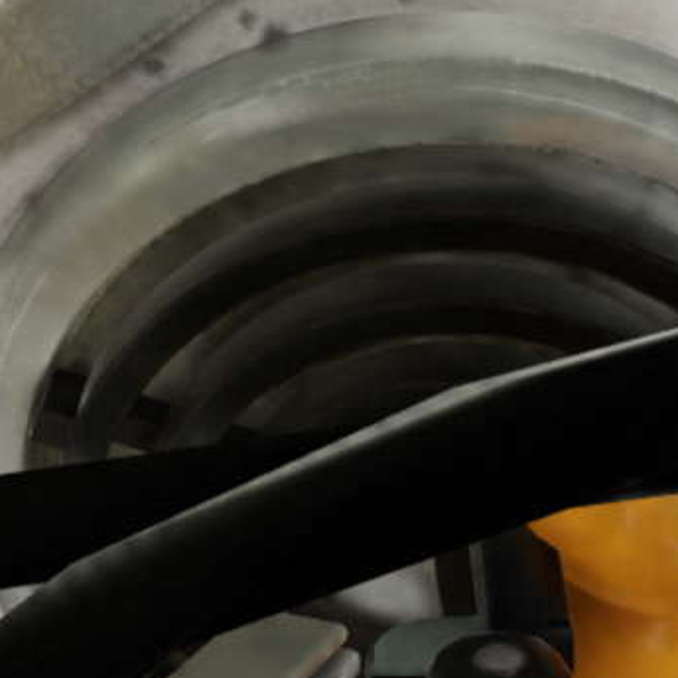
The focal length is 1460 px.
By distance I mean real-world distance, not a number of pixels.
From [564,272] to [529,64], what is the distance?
3.0 centimetres

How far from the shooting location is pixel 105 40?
0.17 m

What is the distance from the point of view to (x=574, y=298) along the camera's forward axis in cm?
17.6

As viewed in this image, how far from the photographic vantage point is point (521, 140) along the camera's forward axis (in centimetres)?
16.6

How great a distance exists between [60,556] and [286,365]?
0.406ft

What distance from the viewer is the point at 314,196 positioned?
0.18 metres

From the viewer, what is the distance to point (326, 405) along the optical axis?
181 mm

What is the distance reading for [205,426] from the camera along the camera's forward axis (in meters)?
0.18

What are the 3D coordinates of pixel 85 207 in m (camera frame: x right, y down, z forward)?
(-0.030, -0.016, 0.174)

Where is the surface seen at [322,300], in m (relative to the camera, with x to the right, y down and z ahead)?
(-0.002, -0.005, 0.176)

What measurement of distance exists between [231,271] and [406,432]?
0.12 meters

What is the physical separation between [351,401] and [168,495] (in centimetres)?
12.6

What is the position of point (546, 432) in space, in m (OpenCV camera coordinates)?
(0.007, 0.003, 0.048)

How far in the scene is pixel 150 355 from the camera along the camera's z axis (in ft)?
0.58

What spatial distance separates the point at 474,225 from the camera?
0.539ft

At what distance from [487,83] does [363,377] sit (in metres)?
0.04

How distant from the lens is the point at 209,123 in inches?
6.61

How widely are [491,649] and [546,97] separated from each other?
6.8 centimetres
